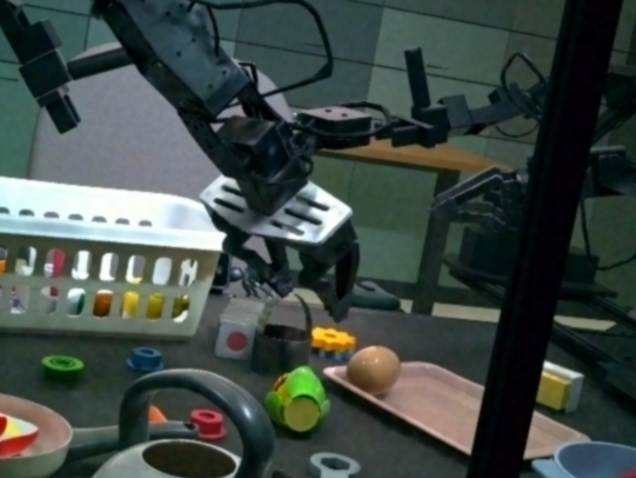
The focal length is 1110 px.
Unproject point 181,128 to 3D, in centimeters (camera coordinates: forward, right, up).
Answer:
(186.9, -23.0, 18.6)

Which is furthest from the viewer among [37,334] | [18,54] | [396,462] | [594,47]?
[18,54]

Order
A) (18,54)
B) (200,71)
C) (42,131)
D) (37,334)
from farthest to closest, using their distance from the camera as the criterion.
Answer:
(42,131)
(18,54)
(37,334)
(200,71)

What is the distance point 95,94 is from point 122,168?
129 millimetres

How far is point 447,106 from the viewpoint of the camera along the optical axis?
1.487m

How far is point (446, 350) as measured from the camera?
122.4 cm

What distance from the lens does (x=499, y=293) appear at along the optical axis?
1.493 m

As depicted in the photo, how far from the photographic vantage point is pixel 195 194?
74.21 inches

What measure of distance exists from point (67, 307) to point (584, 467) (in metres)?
0.499

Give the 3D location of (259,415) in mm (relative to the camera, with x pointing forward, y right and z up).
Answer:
(598, -32, -95)

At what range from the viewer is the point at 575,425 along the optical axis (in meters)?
1.041

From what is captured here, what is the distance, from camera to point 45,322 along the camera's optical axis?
1.015m

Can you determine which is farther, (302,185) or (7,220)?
(7,220)

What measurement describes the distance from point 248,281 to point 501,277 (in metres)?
0.418

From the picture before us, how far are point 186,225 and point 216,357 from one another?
7.25 inches

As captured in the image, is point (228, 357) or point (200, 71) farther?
point (228, 357)

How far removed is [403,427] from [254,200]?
0.240 m

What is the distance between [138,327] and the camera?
105.2cm

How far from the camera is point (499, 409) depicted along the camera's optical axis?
549 mm

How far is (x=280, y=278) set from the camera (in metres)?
0.973

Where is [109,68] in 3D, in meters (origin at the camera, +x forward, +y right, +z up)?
(1.321, -0.249, 0.203)

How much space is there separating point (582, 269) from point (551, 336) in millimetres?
292
